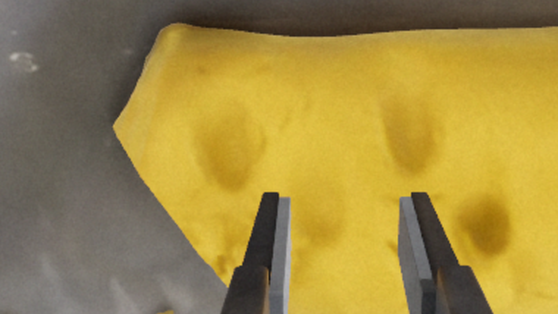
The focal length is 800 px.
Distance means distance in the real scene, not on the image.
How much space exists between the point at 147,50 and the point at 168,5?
2.3 cm

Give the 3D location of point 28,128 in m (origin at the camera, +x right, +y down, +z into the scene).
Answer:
(-0.113, -0.013, 0.370)

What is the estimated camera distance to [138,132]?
326 millimetres

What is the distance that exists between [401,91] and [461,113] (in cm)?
2.4

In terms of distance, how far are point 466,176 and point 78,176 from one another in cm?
18.2

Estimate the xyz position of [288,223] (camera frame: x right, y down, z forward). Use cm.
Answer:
(0.2, 1.6, 19.8)

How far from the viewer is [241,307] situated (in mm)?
152

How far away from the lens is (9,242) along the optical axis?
0.394 m

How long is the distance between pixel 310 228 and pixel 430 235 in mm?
126

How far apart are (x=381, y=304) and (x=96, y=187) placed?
147mm

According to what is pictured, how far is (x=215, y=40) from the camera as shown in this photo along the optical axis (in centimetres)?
32.5

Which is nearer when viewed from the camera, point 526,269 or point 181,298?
point 526,269

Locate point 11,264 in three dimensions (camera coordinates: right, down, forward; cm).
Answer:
(-13.0, 5.2, 39.9)

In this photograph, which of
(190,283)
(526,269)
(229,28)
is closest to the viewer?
(526,269)

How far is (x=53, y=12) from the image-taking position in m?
0.348

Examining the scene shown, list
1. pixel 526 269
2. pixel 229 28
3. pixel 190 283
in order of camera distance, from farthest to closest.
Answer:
pixel 190 283 > pixel 229 28 > pixel 526 269

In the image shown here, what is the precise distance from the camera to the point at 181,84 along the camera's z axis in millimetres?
316

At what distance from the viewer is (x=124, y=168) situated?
37.4cm

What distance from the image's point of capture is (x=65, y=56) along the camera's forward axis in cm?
35.5

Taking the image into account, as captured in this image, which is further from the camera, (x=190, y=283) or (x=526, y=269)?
(x=190, y=283)

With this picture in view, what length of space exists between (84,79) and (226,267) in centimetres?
10.8

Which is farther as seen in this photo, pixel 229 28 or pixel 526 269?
pixel 229 28

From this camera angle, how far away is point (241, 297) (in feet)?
0.508
